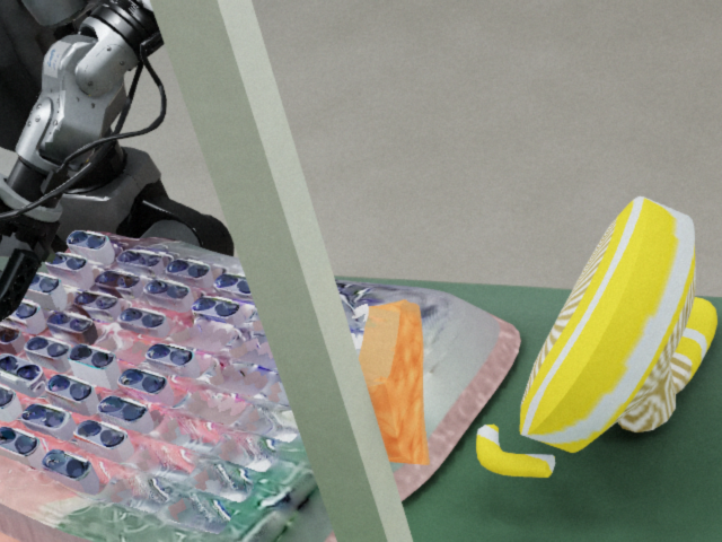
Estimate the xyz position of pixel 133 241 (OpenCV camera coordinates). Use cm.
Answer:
(-24.3, -3.2, 160.1)

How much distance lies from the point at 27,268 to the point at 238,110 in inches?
17.27

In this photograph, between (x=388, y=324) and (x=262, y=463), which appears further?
(x=262, y=463)

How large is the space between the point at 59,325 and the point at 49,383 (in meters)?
0.09

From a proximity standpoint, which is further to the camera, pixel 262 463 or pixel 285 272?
pixel 262 463

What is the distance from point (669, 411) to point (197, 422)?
0.42 meters

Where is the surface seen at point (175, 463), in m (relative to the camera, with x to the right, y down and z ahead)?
(-0.165, 0.171, 1.328)

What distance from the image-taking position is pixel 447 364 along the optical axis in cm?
135.0

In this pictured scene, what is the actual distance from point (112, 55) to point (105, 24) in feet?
0.09

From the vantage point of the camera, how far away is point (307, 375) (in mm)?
1065

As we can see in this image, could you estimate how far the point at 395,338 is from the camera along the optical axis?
1.11 meters

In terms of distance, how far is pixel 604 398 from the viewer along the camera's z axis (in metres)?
1.12

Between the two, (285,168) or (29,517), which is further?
(29,517)

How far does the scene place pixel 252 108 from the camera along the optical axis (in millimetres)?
921

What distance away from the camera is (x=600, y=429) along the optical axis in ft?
3.73

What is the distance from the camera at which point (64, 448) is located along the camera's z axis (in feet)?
4.47

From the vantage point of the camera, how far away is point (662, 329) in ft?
3.65
